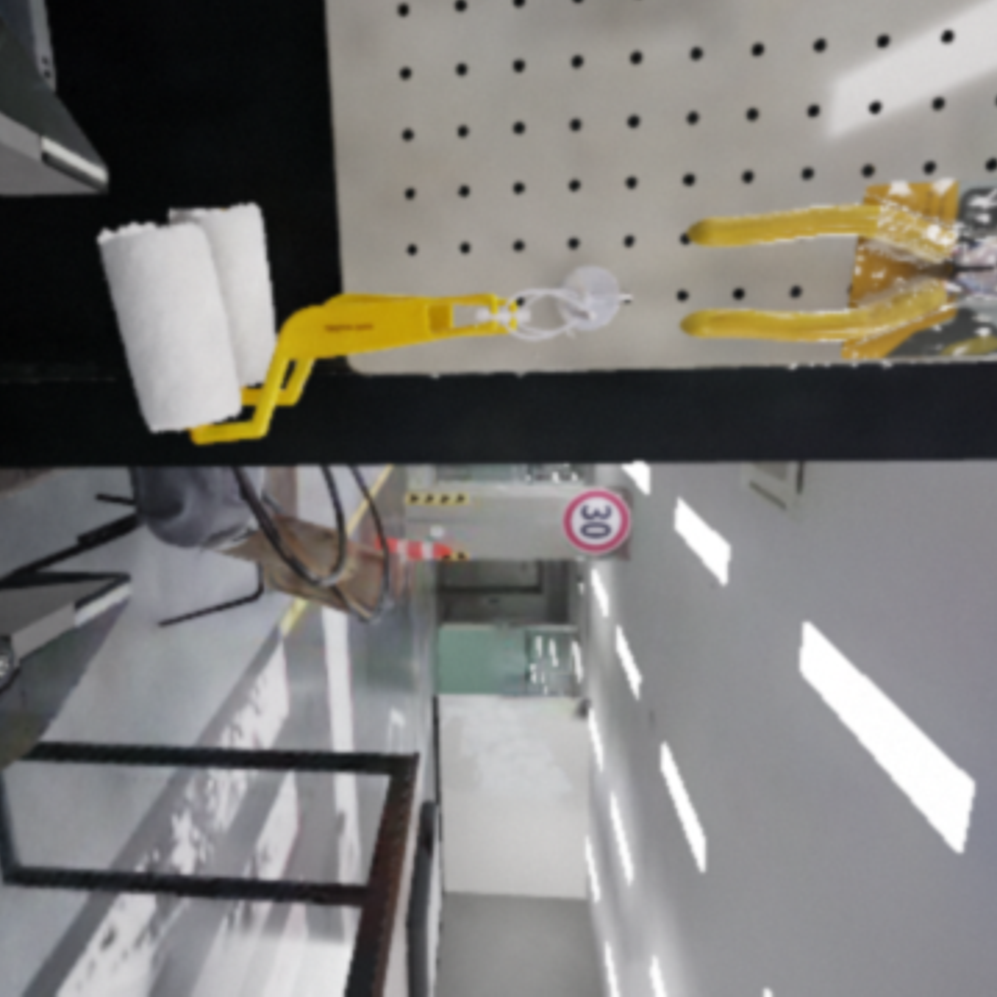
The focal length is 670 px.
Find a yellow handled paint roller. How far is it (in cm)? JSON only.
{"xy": [187, 356], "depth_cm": 27.2}
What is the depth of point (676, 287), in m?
0.358
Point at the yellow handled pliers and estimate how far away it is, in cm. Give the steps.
Position in the image: (909, 279)
Opposite edges: (908, 180), (908, 357)
Span in pixels = 357 − 180 = 177 px
True span ≈ 7.0 cm
Depth = focal length × true span ÷ span in pixels = 670 × 7.0 ÷ 177 = 26.5 cm
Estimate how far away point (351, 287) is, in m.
0.374
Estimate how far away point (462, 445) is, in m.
0.428
